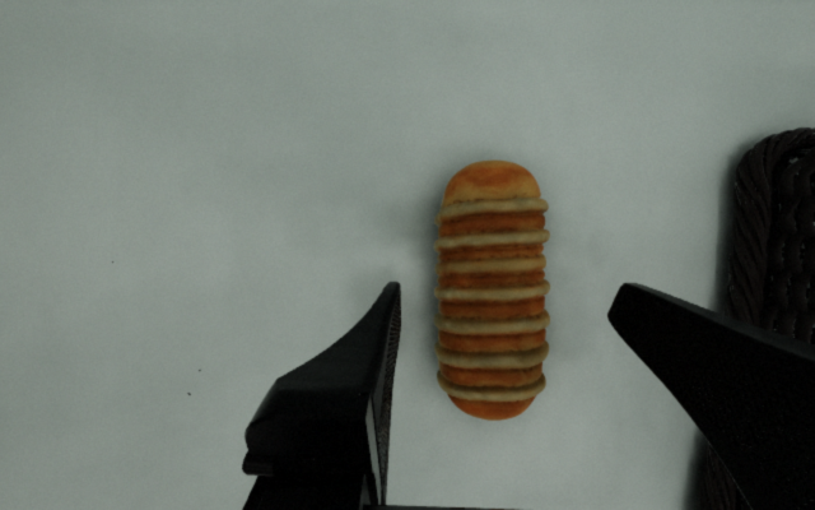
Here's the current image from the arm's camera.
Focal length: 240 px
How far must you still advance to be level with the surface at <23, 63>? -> I'd say 114 mm.
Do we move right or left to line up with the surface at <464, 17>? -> Going by the photo, left.
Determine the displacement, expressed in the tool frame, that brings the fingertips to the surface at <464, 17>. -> The hand-frame displacement from the fingertips to the surface at <464, 17> is 12 mm to the left, 139 mm up and 119 mm forward.
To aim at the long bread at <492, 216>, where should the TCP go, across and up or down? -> It needs 4 mm to the left and 31 mm up.
